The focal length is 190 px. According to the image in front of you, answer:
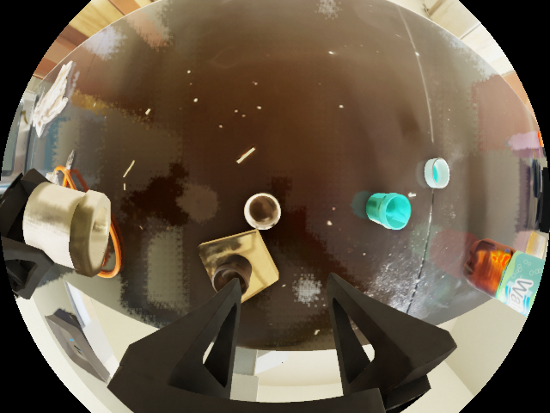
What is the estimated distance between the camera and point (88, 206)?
0.244 ft

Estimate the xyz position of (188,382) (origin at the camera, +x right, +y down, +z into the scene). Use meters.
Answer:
(-0.025, 0.051, 0.034)

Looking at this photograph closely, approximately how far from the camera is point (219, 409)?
2.3 cm

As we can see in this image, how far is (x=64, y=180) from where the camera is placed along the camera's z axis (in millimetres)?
190

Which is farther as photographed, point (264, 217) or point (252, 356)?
point (252, 356)

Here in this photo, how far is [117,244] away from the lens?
0.20 m

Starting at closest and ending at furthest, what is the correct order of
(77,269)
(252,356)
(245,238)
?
(77,269) → (245,238) → (252,356)

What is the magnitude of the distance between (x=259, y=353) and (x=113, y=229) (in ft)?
3.21

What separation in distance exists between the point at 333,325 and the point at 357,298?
3.3 cm

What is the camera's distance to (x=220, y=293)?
0.265 feet

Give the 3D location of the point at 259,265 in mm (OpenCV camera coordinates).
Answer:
(-16, 60, 186)

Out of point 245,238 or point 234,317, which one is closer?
point 234,317

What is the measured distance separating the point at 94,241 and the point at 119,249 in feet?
0.43

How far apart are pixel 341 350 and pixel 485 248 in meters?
0.31

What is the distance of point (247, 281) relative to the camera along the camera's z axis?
151mm

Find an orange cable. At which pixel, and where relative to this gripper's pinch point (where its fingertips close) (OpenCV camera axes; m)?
(118, 251), offset (-0.226, 0.018, 0.093)

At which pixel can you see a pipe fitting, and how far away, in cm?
[82, 240], 6.7 cm

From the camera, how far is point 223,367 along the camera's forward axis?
0.07 m

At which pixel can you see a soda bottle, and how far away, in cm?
(482, 249), 16.2 cm

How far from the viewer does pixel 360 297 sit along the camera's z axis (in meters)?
0.07

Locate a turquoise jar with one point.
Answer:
(379,207)
